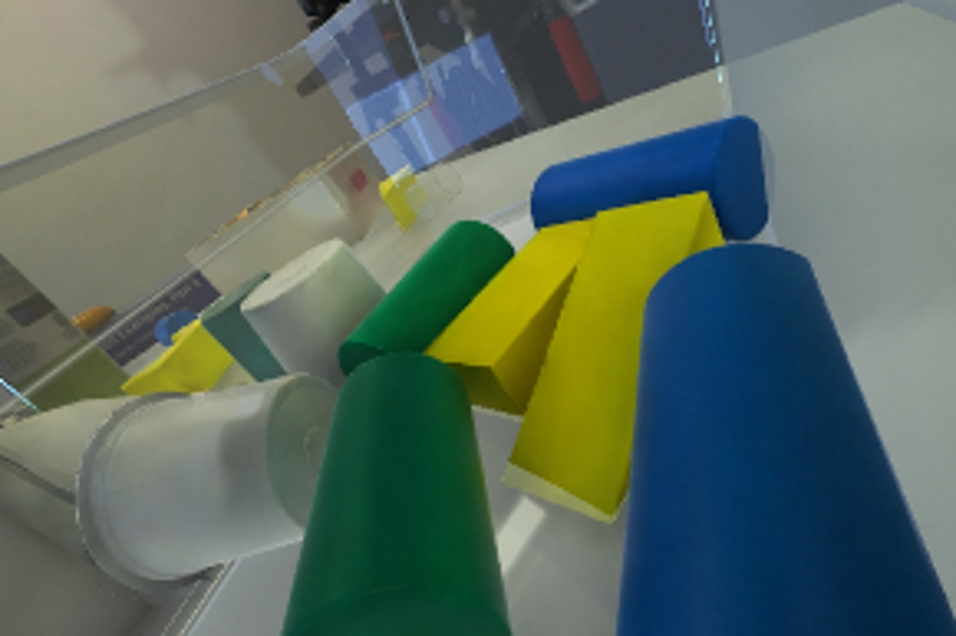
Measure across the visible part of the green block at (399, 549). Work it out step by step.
True size ≈ 2.8 cm
Edges: (307, 528), (500, 573)
Size in the image = √((500 − 307)² + (573 − 528)²) = 198 px
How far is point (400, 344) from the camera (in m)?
0.130
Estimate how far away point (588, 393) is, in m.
0.099
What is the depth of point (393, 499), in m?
0.073
